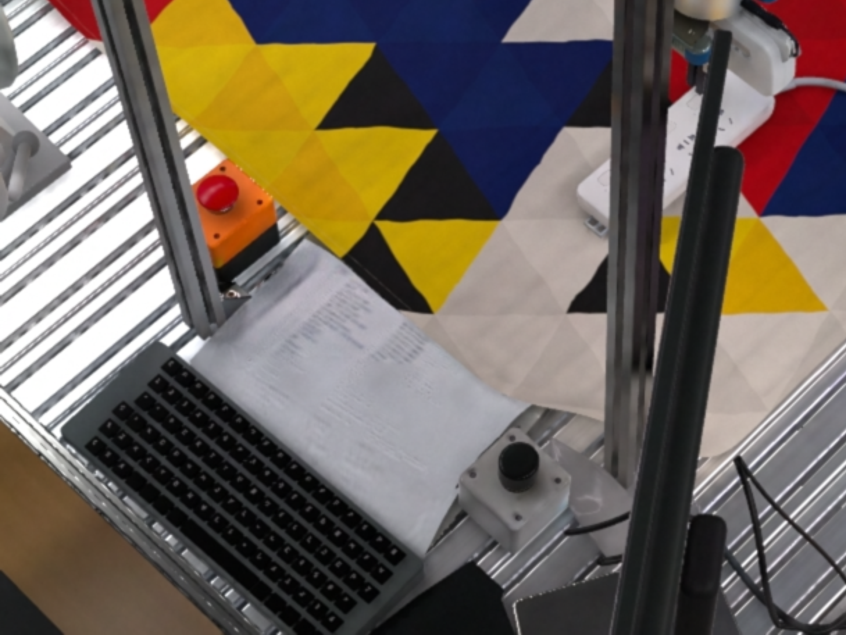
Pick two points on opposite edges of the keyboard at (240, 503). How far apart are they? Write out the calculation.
Real span ≈ 13.1 cm
Endpoints: (196, 556), (288, 447)
Span in pixels = √((288 - 196)² + (556 - 447)²) = 143 px
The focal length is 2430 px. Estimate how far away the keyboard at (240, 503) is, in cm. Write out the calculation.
Distance from the camera = focal length · real span / span in pixels = 2430 · 13.1 / 143 = 222.6 cm
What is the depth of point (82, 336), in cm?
230.1
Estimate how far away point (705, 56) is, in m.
2.23
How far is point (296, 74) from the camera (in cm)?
245.3
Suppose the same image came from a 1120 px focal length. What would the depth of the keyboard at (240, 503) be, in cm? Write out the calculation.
Distance from the camera = focal length · real span / span in pixels = 1120 · 13.1 / 143 = 102.6 cm
